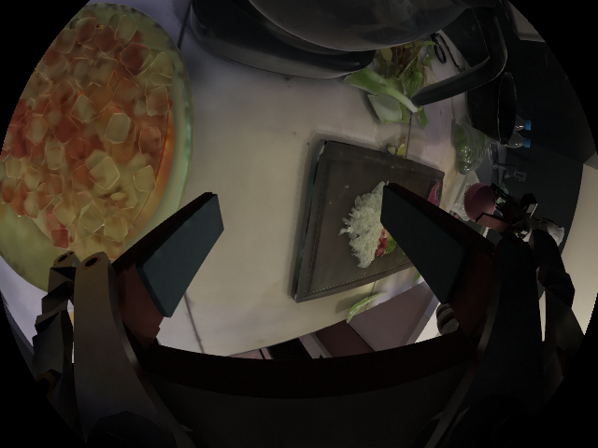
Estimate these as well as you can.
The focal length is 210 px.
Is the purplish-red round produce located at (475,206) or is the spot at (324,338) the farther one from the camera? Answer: the spot at (324,338)
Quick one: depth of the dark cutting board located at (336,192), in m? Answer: 0.234m
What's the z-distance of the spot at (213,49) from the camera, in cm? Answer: 12.8cm
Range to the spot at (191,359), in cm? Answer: 2.0cm
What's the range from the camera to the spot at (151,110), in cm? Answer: 10.1cm
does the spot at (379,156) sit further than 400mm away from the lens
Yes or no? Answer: no
